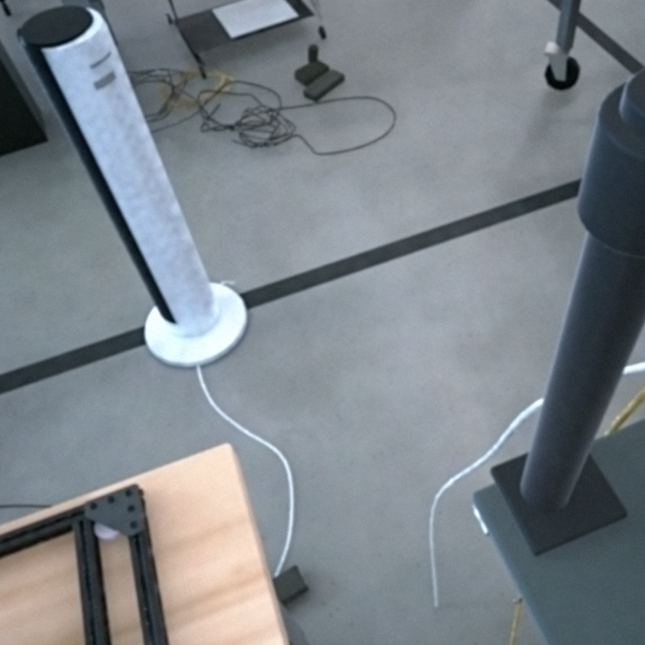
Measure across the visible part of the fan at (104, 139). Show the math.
Real size ≈ 93.7 cm
Endpoints: (41, 11), (213, 360)
Apparent size = √((213 − 41)² + (360 − 11)²) = 389 px
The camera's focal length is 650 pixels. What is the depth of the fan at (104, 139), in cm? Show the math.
Depth = focal length × real size / apparent size = 650 × 93.7 / 389 = 156.6 cm
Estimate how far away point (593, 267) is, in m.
0.32
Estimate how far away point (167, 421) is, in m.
1.76
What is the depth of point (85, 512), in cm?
73.8
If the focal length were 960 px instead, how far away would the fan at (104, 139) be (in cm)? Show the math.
Depth = focal length × real size / apparent size = 960 × 93.7 / 389 = 231.2 cm
